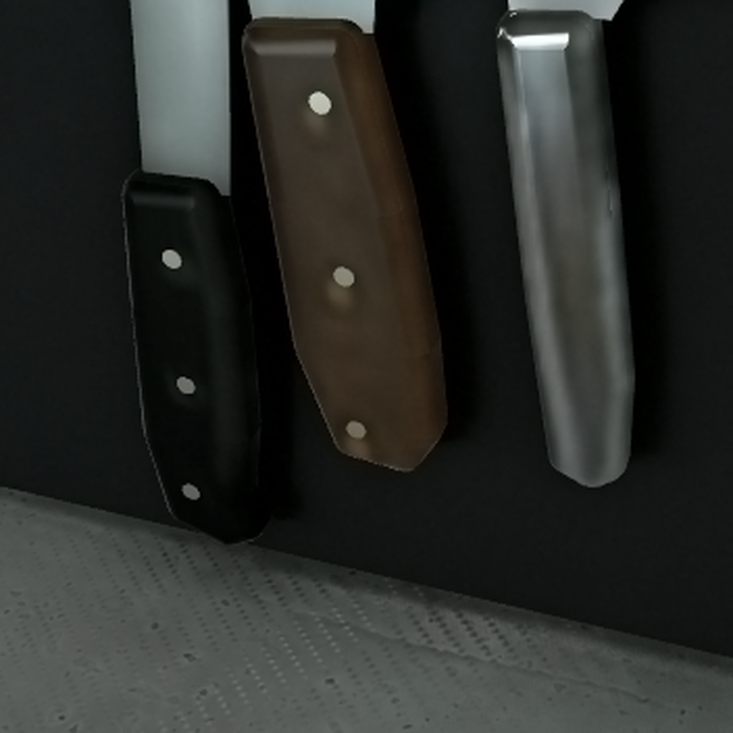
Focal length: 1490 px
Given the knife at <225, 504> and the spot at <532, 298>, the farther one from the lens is the knife at <225, 504>.
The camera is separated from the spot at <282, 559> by 17.3 inches.
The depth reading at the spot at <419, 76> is 13.3 inches.
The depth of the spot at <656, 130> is 12.7 inches.
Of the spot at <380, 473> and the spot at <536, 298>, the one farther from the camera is the spot at <380, 473>.
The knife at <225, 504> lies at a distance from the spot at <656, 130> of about 6.3 inches.
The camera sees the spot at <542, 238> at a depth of 12.8 inches.
